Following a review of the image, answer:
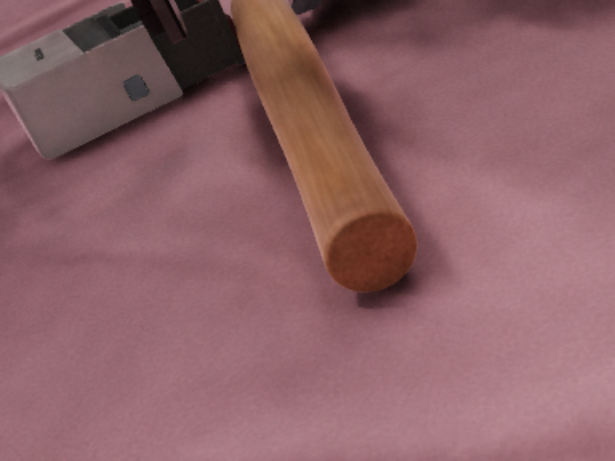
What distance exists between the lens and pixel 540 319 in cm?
23.8

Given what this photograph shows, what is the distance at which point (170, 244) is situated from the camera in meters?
0.334

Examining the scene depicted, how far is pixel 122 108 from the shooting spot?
1.417ft

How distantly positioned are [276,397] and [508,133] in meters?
0.127

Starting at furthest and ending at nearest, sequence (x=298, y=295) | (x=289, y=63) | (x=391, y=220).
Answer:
(x=289, y=63), (x=298, y=295), (x=391, y=220)

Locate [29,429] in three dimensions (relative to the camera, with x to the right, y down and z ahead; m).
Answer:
(-0.080, 0.058, 0.275)

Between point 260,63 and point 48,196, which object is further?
point 48,196

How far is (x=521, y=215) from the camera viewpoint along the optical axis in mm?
276

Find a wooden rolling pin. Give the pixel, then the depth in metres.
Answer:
(292,69), 0.351 metres

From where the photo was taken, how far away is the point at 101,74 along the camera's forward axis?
42.2 cm

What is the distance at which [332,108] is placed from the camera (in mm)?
322

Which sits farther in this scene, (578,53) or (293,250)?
(578,53)

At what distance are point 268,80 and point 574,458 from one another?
0.668 feet

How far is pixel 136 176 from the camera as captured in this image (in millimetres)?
388

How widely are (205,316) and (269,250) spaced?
1.28 inches

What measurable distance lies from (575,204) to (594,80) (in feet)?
0.237

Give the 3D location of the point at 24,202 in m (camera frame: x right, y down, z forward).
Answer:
(-0.120, -0.012, 0.406)

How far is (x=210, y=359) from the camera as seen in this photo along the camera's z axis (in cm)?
27.2
